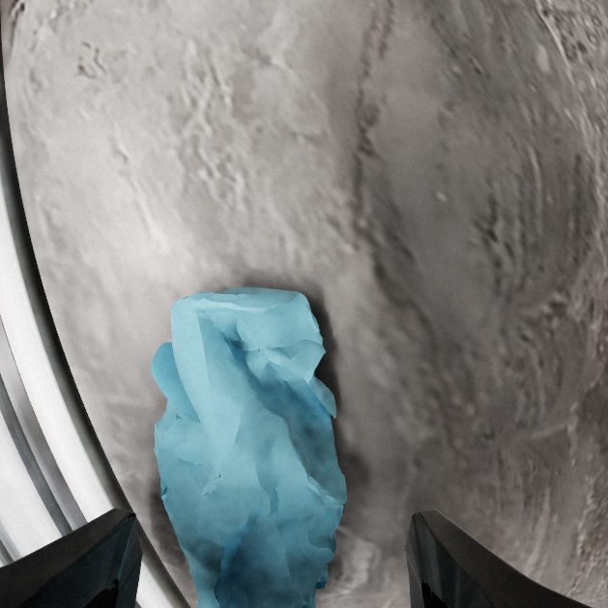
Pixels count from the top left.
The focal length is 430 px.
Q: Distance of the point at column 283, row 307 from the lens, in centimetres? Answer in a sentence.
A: That's 7.3 cm.
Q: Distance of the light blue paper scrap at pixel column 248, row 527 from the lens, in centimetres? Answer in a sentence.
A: That's 7.0 cm.
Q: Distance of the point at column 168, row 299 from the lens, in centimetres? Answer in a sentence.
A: That's 8.4 cm.
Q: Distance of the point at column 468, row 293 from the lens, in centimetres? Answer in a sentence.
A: That's 8.6 cm.
